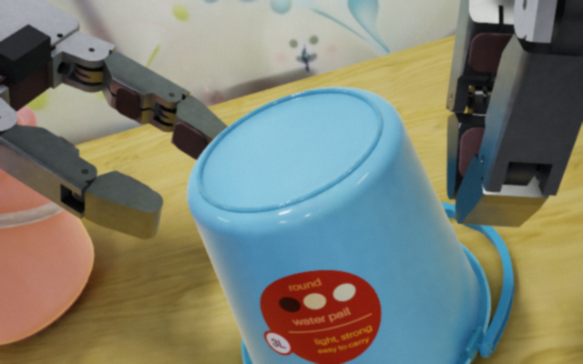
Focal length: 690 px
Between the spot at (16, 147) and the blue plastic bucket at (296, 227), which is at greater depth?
The spot at (16, 147).
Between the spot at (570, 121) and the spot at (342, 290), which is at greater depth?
The spot at (342, 290).
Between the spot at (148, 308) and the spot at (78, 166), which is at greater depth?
The spot at (148, 308).
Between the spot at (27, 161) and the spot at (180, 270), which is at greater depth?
The spot at (180, 270).
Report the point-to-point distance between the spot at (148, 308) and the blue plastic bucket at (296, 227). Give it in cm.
30.3 centimetres.
